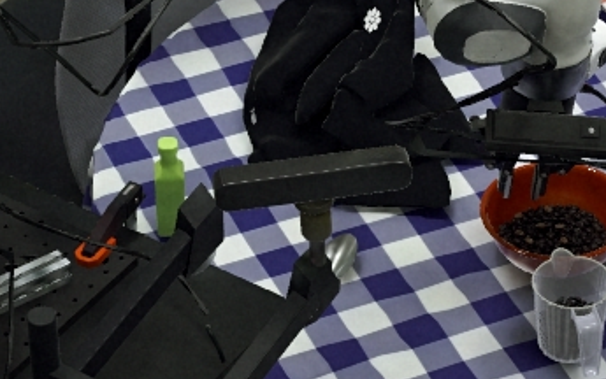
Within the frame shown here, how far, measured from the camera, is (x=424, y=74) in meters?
3.61

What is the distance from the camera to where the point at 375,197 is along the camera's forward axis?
347.2 cm

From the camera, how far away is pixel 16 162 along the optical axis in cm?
394.0

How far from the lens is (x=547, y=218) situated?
11.243ft

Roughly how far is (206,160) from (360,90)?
19.3 cm

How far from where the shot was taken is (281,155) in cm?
349.9

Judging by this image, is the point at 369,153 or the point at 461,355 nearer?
the point at 369,153

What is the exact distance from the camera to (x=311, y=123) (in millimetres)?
3549

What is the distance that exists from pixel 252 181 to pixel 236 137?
0.78 meters

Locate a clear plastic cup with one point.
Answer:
(564, 337)

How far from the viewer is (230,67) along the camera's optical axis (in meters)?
3.68

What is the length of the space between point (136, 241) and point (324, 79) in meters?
0.40

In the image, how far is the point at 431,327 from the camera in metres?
3.33

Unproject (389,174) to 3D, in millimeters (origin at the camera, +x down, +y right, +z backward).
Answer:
(-13, 76, -2811)

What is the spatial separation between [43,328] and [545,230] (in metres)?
0.78

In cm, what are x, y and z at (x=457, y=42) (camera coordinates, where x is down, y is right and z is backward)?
(-14.3, 15.0, -309.9)

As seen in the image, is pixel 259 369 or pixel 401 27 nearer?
pixel 259 369

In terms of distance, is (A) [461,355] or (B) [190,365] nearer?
(B) [190,365]

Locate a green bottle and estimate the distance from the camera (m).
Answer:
(174, 190), 3.404 m
